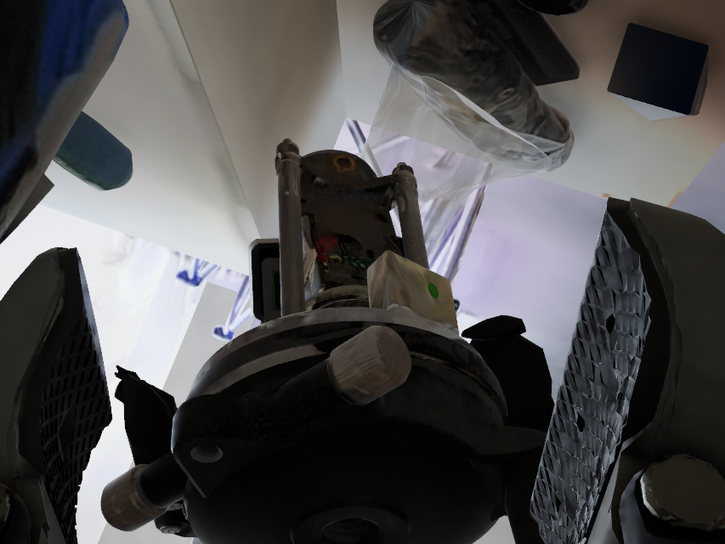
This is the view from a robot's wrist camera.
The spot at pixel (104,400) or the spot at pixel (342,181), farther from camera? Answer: the spot at pixel (342,181)
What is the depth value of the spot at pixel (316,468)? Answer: 23.8 centimetres
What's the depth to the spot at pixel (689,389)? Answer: 8.6 centimetres
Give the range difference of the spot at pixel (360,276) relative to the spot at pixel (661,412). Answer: 22.4 centimetres
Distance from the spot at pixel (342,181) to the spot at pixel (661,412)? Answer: 25.3 centimetres
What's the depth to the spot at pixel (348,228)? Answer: 32.6 centimetres
